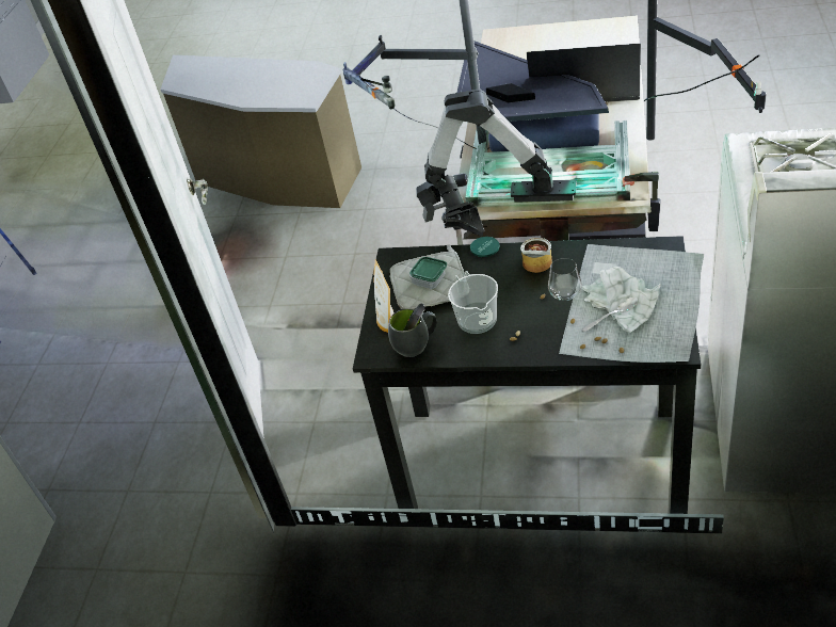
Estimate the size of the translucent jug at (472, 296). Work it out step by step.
True size ≈ 16.3 cm
Endpoints: (471, 333), (473, 274)
Size in pixels = sqrt((473 - 471)^2 + (333 - 274)^2) = 59 px
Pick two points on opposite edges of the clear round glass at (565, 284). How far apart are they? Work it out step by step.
True size ≈ 11.6 cm
Endpoints: (565, 258), (565, 300)
Size in pixels = 300 - 258 = 42 px
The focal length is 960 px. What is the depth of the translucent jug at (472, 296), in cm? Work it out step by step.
Depth = focal length * true size / size in pixels = 960 * 16.3 / 59 = 265.2 cm
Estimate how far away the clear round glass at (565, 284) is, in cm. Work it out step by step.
Depth = focal length * true size / size in pixels = 960 * 11.6 / 42 = 265.1 cm
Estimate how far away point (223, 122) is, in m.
4.29
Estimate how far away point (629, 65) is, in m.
3.19
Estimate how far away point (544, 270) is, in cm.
274.3
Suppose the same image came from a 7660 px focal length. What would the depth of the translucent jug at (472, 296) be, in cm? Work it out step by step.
Depth = focal length * true size / size in pixels = 7660 * 16.3 / 59 = 2116.2 cm
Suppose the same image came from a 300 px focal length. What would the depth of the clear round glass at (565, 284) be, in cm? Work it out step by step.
Depth = focal length * true size / size in pixels = 300 * 11.6 / 42 = 82.9 cm
